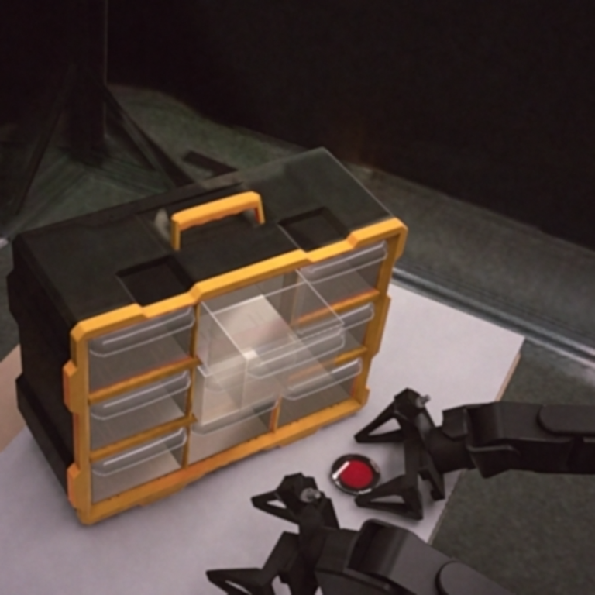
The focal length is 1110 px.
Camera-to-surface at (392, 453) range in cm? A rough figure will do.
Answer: 139 centimeters
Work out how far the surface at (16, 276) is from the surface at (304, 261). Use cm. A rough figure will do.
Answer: 30 centimeters
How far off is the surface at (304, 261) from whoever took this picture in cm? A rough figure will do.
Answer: 116 centimeters
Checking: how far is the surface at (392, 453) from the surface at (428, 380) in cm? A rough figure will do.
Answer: 14 centimeters
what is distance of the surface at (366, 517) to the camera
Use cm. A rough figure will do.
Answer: 131 centimeters
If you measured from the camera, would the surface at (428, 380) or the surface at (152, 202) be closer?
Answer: the surface at (152, 202)
